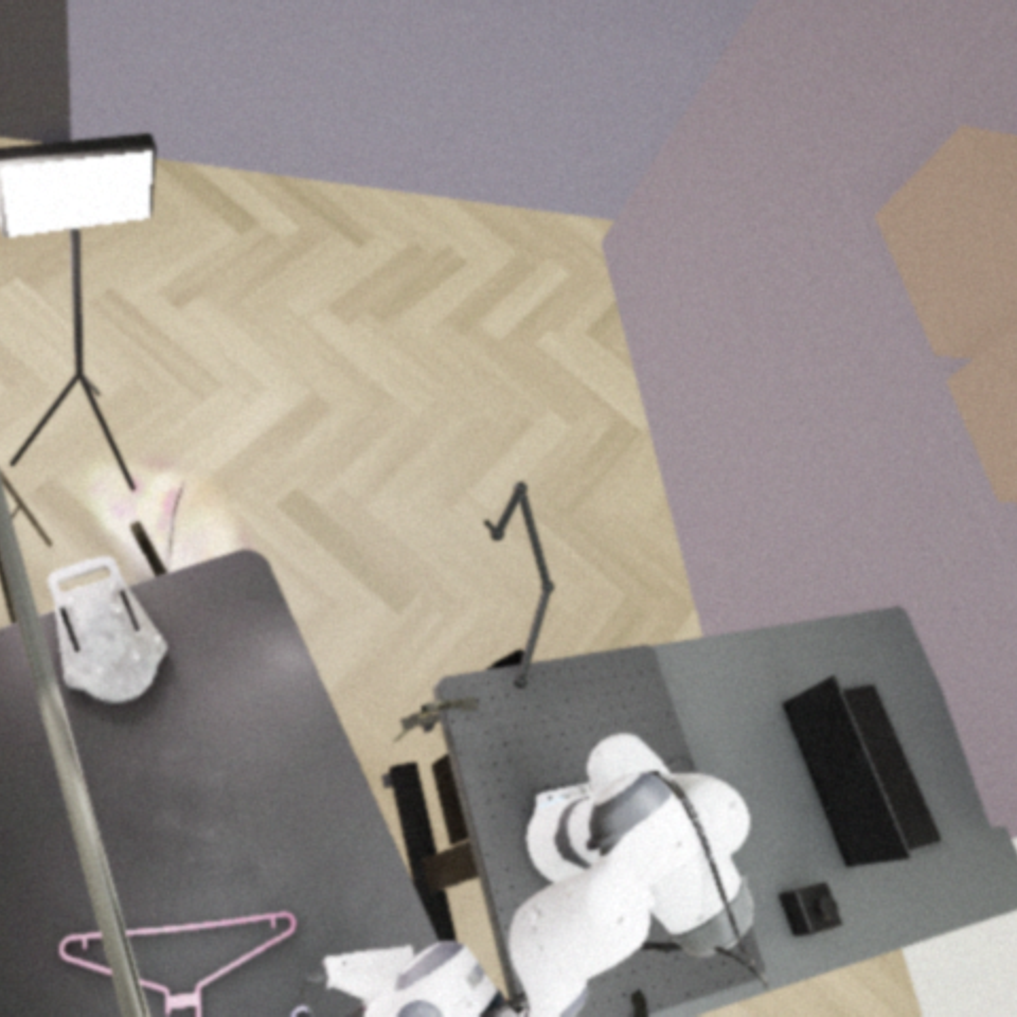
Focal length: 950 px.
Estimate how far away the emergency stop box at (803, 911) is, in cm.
180.7
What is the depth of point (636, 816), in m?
1.100
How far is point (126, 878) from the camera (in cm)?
160.5
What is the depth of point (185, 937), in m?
1.590
